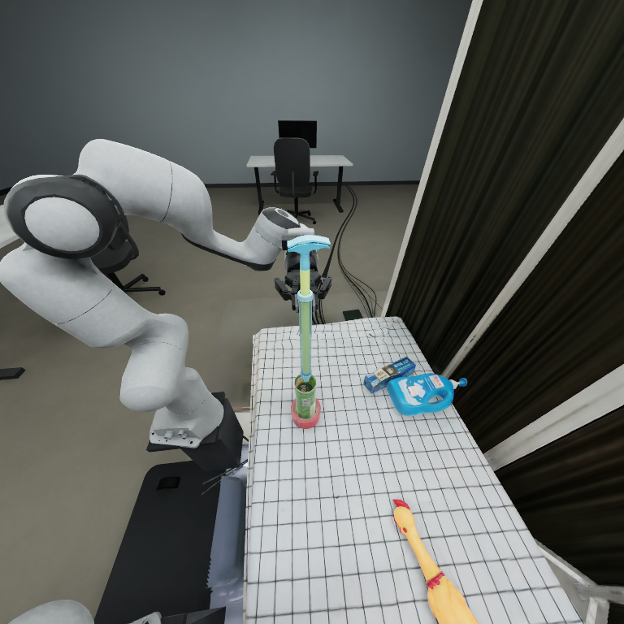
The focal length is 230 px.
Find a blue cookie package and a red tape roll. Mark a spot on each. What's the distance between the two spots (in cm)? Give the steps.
Blue cookie package: pixel (380, 381), depth ≈ 85.4 cm
Red tape roll: pixel (312, 422), depth ≈ 75.1 cm
Difference across the image ≈ 27.1 cm
Depth difference = 85.4 − 75.1 = 10.3 cm
Distance = √(difference across the image² + depth difference²) = √(27.1² + 10.3²) = 29.0 cm
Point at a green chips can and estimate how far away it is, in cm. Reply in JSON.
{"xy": [303, 409], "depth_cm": 72.0}
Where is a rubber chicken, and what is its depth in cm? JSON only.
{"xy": [448, 604], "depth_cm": 46.9}
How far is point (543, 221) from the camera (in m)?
0.788
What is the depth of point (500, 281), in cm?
95.8
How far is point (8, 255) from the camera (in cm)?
34.0
